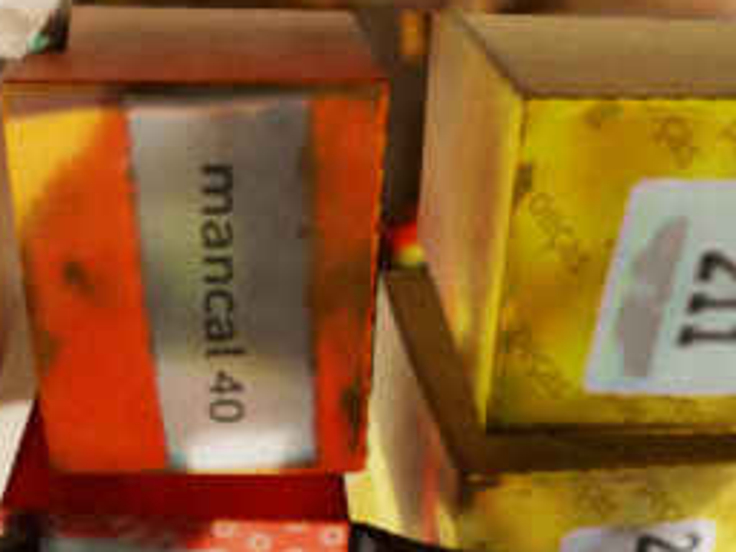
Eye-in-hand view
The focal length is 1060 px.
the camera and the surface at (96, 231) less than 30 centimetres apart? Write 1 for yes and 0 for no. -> 1
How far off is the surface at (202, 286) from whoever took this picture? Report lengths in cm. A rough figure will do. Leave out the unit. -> 15
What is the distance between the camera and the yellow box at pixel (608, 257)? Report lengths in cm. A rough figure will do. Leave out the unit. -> 17
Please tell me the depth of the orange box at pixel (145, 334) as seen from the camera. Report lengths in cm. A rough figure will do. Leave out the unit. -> 16
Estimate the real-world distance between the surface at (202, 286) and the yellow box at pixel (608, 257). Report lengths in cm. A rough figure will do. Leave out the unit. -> 6
